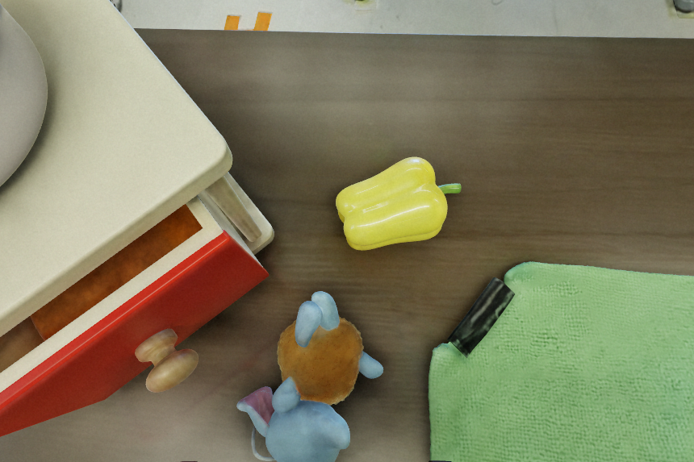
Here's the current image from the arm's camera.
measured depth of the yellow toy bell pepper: 18 cm
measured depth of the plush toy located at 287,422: 16 cm
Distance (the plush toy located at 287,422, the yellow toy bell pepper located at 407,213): 12 cm
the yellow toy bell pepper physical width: 4 cm
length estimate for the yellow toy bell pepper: 7 cm
